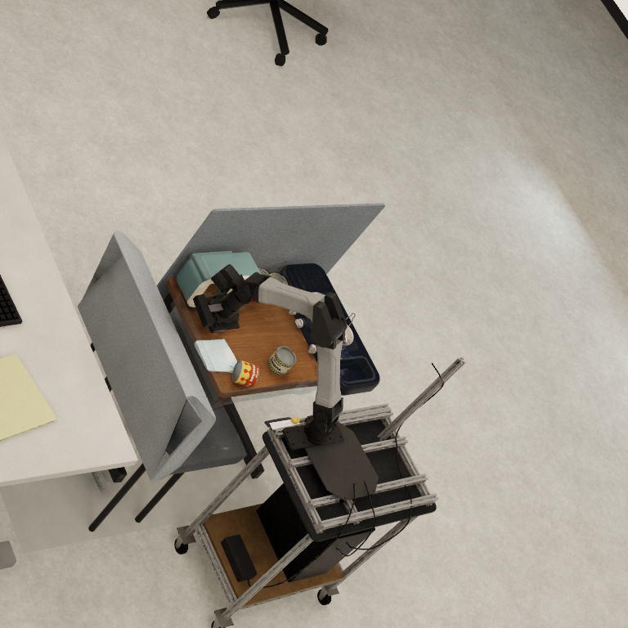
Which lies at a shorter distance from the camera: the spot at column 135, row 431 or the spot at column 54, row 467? the spot at column 54, row 467
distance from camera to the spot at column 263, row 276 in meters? 3.8 metres
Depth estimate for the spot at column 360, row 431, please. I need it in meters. 4.1 metres
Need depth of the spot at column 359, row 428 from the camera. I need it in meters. 4.2 metres
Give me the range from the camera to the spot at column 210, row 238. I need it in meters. 4.0 metres
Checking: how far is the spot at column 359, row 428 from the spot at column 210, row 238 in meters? 0.7 metres
